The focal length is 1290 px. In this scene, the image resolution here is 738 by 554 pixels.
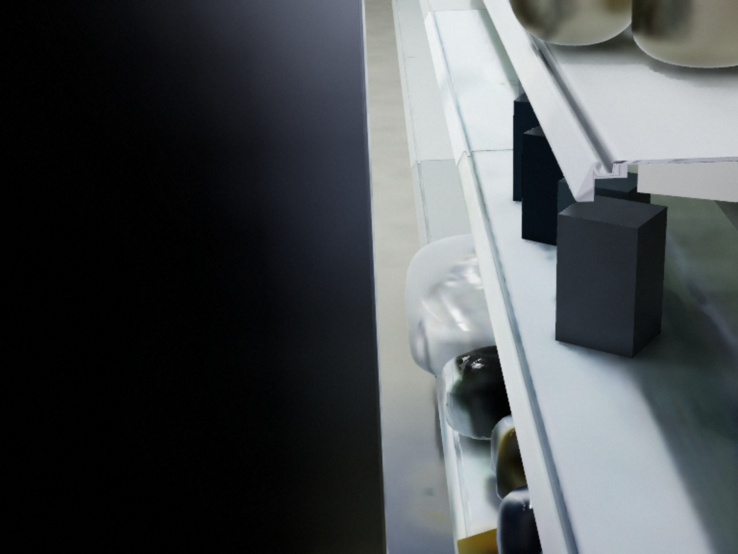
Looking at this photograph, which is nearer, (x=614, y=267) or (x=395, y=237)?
(x=614, y=267)

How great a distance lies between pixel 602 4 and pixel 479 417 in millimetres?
944

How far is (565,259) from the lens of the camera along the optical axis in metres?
1.39

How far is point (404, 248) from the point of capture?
3137 mm

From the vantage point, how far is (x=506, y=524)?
1569mm

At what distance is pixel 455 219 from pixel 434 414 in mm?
704

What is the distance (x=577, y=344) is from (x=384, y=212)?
199.1cm

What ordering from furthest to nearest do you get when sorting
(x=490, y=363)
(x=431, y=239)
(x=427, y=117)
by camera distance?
(x=427, y=117) > (x=431, y=239) > (x=490, y=363)

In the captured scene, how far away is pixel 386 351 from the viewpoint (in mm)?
2605

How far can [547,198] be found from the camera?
1684 millimetres

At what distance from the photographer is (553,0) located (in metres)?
1.14

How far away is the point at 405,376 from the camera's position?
249.9 cm

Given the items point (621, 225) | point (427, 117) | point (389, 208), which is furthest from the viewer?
point (427, 117)

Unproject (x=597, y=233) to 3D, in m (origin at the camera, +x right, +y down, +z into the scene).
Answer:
(0.241, -0.046, 1.358)

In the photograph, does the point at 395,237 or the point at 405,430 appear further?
the point at 395,237

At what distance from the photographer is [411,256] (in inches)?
121.59

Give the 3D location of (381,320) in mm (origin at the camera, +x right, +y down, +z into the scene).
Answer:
(28, 93, 2745)

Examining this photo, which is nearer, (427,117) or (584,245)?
(584,245)

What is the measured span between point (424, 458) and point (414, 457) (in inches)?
0.67

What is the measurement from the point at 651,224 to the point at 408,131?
7.726 feet

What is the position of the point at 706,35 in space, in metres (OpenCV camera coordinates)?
(0.275, -0.197, 1.051)

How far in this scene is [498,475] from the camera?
1798 mm

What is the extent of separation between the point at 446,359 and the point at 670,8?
3.709ft
